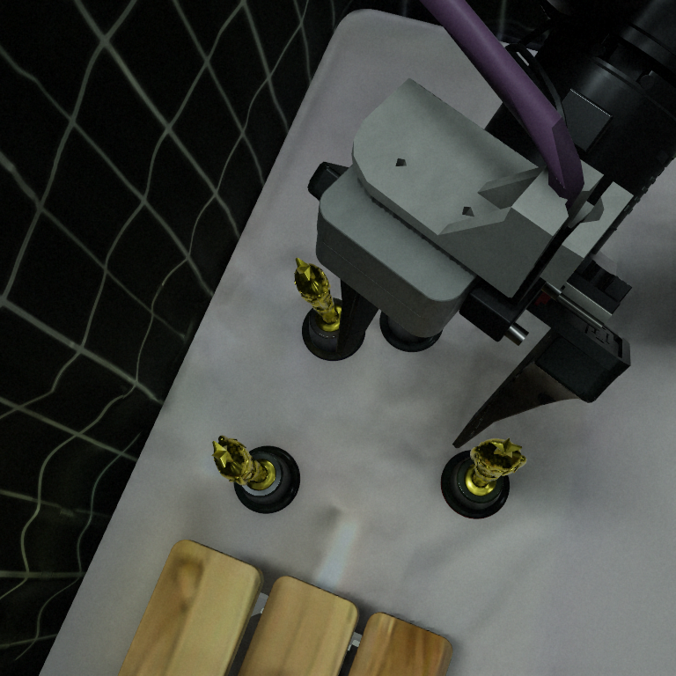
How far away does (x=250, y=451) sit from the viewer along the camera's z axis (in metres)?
0.58

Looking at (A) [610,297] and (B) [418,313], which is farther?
(A) [610,297]

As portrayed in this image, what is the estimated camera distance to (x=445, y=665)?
19.00 inches

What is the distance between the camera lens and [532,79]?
0.696ft

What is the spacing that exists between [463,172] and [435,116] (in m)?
0.02

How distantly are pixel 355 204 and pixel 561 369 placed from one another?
3.36 inches

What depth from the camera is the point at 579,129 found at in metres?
0.23

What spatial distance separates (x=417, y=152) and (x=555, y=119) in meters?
0.05

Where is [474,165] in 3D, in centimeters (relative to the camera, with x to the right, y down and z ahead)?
(3.3, -4.2, 18.7)

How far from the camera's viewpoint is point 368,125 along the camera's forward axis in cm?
18.9

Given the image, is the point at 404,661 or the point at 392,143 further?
the point at 404,661

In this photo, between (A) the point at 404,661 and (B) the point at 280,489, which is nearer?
(A) the point at 404,661

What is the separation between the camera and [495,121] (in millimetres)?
259

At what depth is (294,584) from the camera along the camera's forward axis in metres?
0.47

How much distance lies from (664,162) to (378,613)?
345mm

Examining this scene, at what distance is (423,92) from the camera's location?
0.20m

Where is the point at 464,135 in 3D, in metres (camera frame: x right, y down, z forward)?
(0.031, -0.050, 0.191)

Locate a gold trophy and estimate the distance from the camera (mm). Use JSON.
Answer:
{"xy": [491, 461], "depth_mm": 452}
